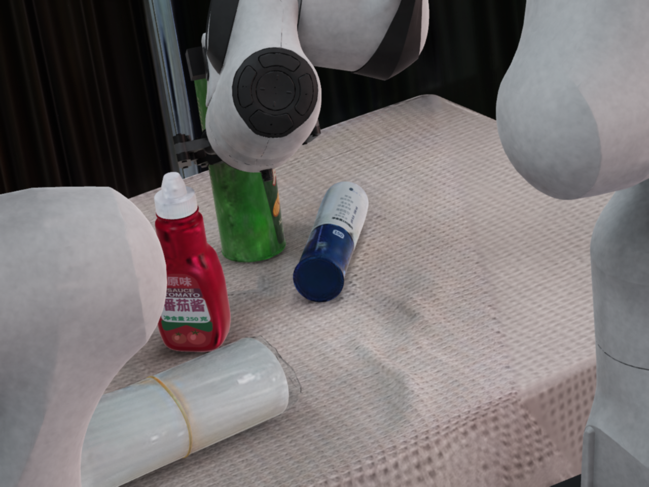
[INFO] farther from lens, the point at (215, 297) or the point at (608, 258): point at (215, 297)
[INFO] the point at (346, 266) camera depth (m): 1.75
[INFO] depth excess of the point at (640, 441) over the point at (5, 344) (m): 0.28
[INFO] camera-to-point at (87, 373) distance (m): 1.04
[INFO] distance from camera to the point at (52, 396) (m): 1.03
[INFO] the point at (608, 258) / the point at (346, 266) distance (m): 0.52
